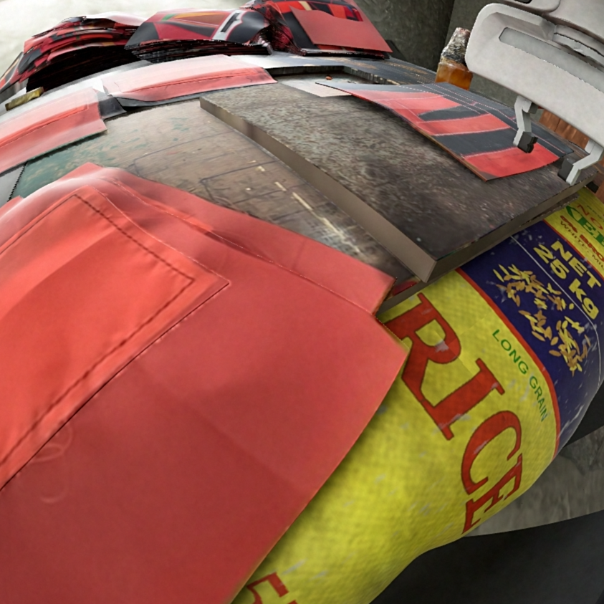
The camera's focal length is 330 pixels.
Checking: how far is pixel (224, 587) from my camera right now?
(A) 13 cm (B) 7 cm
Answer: B
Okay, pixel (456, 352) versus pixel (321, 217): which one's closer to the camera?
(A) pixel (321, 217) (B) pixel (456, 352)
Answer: B
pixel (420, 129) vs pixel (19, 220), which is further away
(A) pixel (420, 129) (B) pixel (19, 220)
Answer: A
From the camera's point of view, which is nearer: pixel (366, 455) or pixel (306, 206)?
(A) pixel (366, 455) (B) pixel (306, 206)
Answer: A
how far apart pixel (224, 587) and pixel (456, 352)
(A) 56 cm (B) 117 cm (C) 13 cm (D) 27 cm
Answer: C
